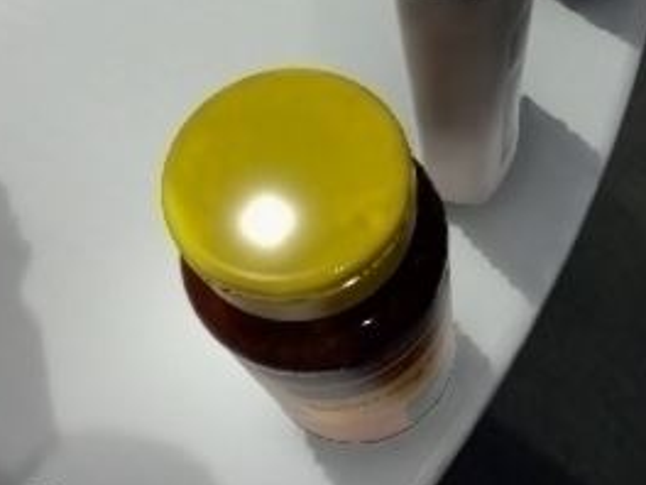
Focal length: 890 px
**Question:** Compare the depth of the spot at (400,469) and the spot at (424,380); which is closer to the camera?
**Answer:** The spot at (424,380) is the nearer one.

**Question:** What's the distance to the spot at (627,371) from the camera position, in inches?
**Answer:** 49.4 inches or so.

**Question:** Camera-to-shampoo bottle at (466,57) range, in inches?
**Answer:** About 7.2 inches from the camera.

**Question:** Range to the spot at (409,37), in inches?
**Answer:** Roughly 7.2 inches from the viewpoint.

